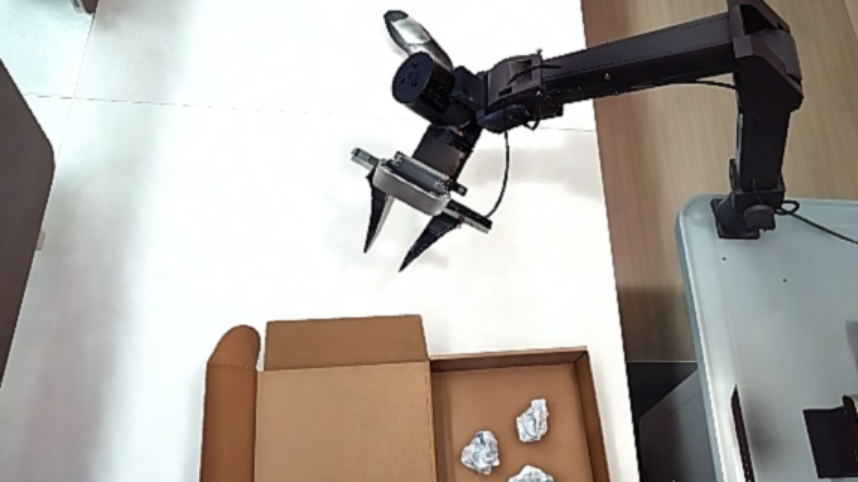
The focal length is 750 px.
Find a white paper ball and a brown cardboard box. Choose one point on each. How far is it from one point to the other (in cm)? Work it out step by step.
White paper ball: pixel (478, 457), depth ≈ 83.0 cm
Brown cardboard box: pixel (300, 451), depth ≈ 76.5 cm
Difference across the image ≈ 18.4 cm
Depth difference = 83.0 - 76.5 = 6.5 cm
Total distance = √(difference across the image² + depth difference²) = √(18.4² + 6.5²) = 19.5 cm
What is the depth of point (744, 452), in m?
0.907
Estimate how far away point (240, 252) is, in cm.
91.3
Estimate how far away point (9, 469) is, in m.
0.766
